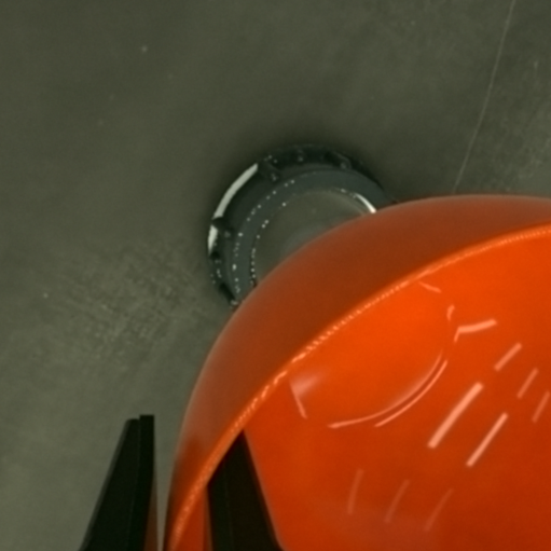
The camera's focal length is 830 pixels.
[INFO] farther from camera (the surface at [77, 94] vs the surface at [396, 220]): surface at [77, 94]
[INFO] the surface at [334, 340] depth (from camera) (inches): 7.1
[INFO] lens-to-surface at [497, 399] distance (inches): 7.6
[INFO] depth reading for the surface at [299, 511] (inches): 7.3
